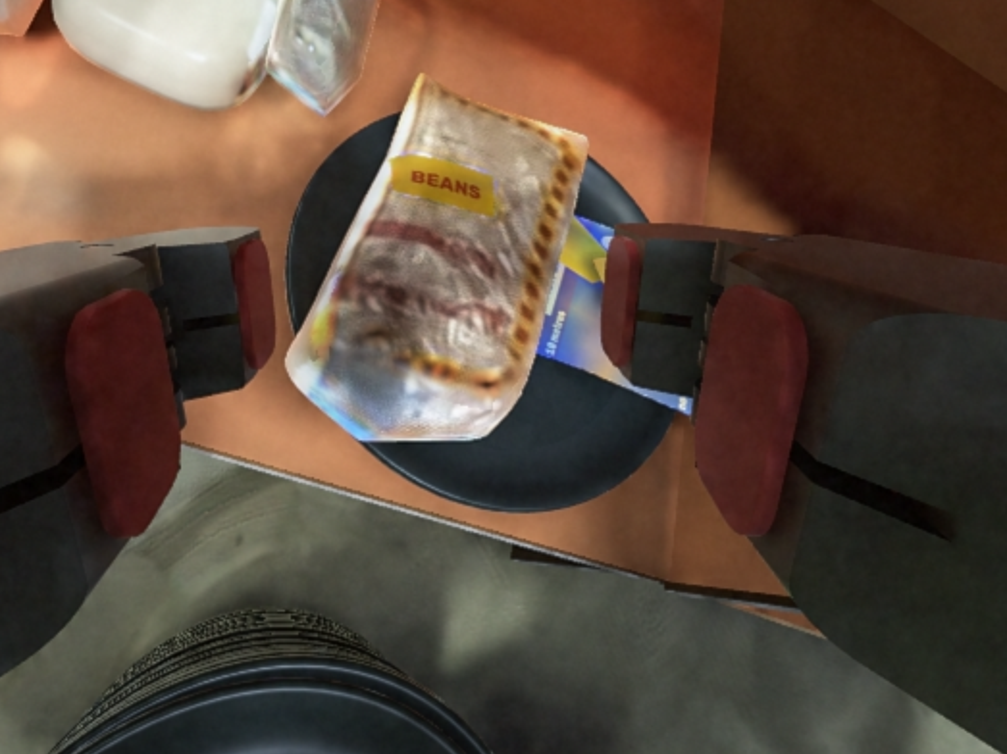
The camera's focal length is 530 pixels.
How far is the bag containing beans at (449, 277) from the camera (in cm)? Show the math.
Actual size ≈ 10.1 cm
Opposite edges: (348, 230), (542, 321)
Apparent size = √((542 - 348)² + (321 - 230)²) = 214 px
Distance = focal length · actual size / apparent size = 530 · 10.1 / 214 = 25.0 cm
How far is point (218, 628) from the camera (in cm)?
34.8
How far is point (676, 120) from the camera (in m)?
0.452
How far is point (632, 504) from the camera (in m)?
0.324
